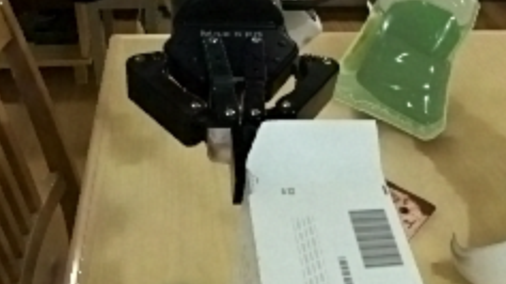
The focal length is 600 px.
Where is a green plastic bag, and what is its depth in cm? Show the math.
Location: (415, 24)
Edge pixels: (364, 23), (454, 64)
Size in the image = sqrt((454 - 364)**2 + (64 - 23)**2) = 99 px
True size ~ 13.3 cm
Depth = focal length * true size / size in the image = 600 * 13.3 / 99 = 80.6 cm
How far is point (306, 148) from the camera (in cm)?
29.3
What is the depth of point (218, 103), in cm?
32.1
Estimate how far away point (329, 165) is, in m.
0.29
